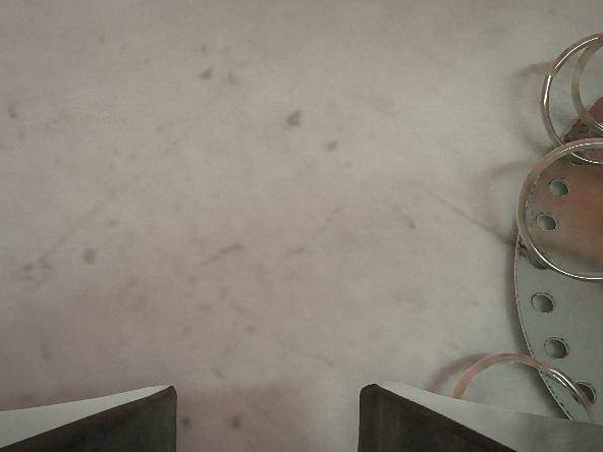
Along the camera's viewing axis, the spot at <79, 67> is 16.0 centimeters out.
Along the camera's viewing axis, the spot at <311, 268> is 14.0 centimeters out.
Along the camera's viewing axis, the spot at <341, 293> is 13.7 centimeters out.
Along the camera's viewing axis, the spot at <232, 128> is 15.4 centimeters out.
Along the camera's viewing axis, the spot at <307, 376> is 13.0 centimeters out.
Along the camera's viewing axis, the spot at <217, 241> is 14.1 centimeters out.
